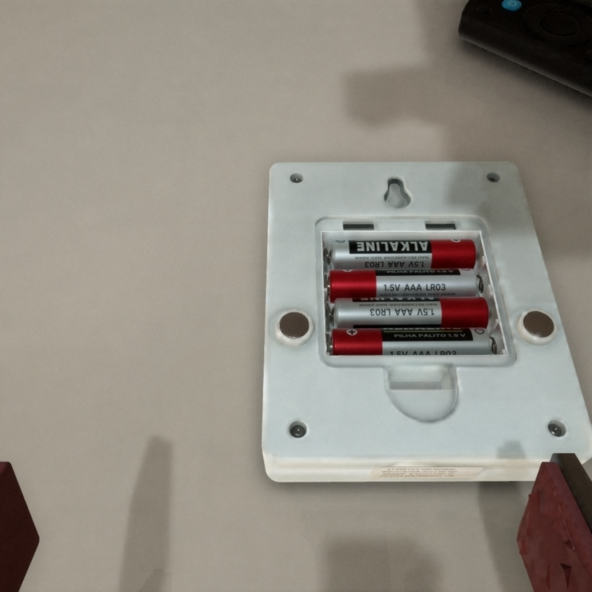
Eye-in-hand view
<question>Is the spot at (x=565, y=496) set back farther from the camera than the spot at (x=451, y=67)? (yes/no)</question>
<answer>no</answer>
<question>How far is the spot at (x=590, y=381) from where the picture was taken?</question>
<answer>17.8 cm</answer>
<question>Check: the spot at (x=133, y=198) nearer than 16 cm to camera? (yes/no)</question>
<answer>no</answer>
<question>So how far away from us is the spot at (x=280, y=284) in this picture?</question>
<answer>16.3 cm</answer>
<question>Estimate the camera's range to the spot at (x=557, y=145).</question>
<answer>23.3 cm</answer>
